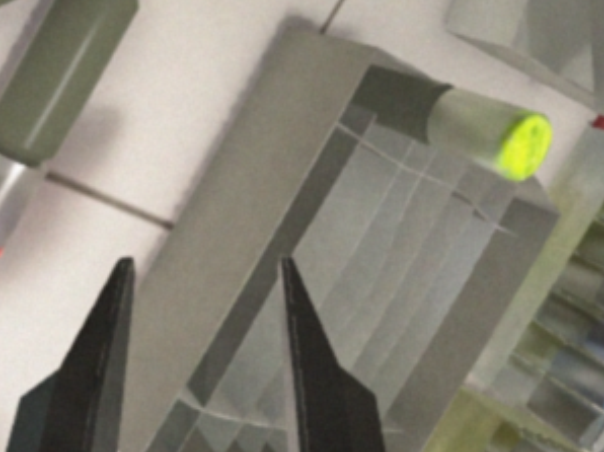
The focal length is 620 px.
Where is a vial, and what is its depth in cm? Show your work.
Position in the image: (61, 43)
Endpoints: (0, 97), (68, 134)
Apparent size = sqrt((68 - 0)^2 + (134 - 97)^2) = 77 px
True size: about 1.9 cm
Depth = focal length * true size / apparent size = 620 * 1.9 / 77 = 15.3 cm
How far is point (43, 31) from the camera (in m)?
0.154
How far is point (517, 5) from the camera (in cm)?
22.6
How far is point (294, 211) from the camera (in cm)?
20.7
